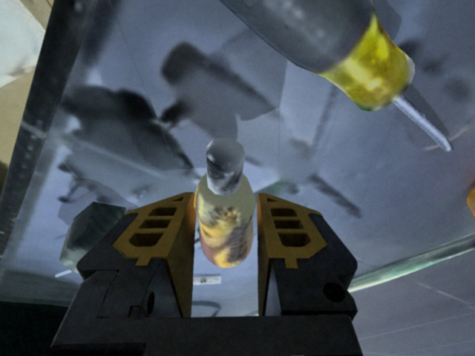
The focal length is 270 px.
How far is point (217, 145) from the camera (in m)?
0.096
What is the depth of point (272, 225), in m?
0.105
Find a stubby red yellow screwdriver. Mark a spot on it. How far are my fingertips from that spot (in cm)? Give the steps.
Where the fingertips would meet: at (226, 202), depth ≈ 14.7 cm
Stubby red yellow screwdriver: at (228, 211), depth ≈ 10.8 cm
Forward = object depth − fingertip depth = 10.8 − 14.7 = -3.9 cm
Right of the fingertips ≈ 0.3 cm
Down from the fingertips ≈ 0.0 cm
Total distance = √(forward² + right² + down²) = √((-3.9)² + 0.3² + 0.0²) = 3.9 cm
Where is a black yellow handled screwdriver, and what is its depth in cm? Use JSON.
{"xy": [340, 56], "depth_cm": 10.2}
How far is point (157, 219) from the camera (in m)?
0.109
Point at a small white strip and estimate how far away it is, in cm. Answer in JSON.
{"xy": [212, 279], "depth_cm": 32.6}
